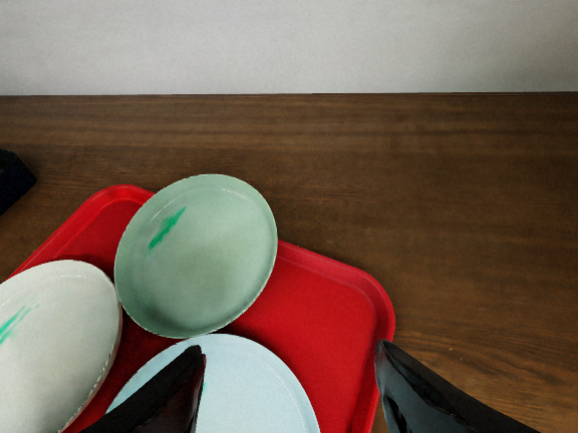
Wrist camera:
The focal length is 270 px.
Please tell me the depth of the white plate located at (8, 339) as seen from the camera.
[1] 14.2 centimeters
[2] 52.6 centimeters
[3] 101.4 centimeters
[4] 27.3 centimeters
4
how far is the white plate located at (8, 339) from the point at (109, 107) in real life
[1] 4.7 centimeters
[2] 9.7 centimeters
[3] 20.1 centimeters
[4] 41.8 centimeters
4
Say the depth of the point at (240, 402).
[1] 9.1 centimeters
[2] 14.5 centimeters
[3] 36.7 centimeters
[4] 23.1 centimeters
4
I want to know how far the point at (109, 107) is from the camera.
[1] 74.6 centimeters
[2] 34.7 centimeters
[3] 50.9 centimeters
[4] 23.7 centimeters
3
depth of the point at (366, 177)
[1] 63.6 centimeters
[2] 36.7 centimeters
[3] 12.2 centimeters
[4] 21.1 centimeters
2
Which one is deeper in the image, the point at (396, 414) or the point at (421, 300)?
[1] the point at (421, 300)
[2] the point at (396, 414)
1
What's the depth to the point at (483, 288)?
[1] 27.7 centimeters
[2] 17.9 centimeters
1
